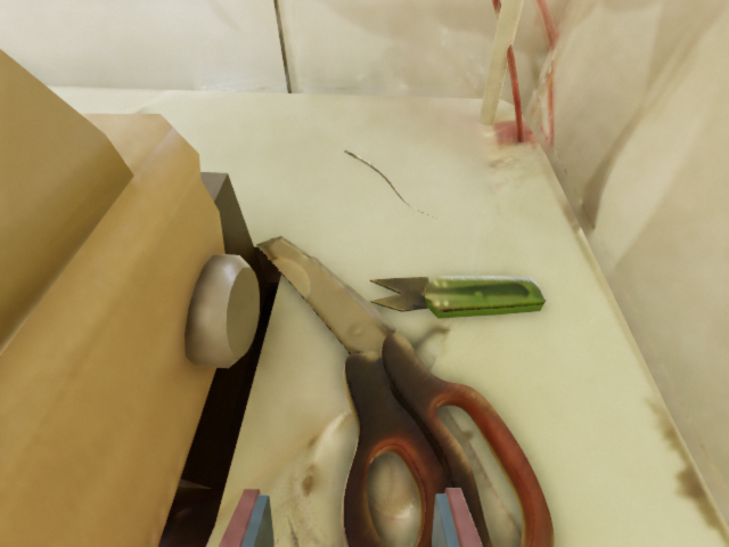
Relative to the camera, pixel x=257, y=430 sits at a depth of 0.173 metres.
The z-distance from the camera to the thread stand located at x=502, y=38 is 0.279 metres.
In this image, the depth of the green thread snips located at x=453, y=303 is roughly 0.211 metres.
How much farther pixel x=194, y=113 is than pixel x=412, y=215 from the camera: 0.093 metres.
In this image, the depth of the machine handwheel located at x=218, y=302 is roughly 0.152 metres.
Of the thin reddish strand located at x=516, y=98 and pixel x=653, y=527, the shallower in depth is pixel x=653, y=527.
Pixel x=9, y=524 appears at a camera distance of 0.076 metres.
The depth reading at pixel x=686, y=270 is 0.205 metres.
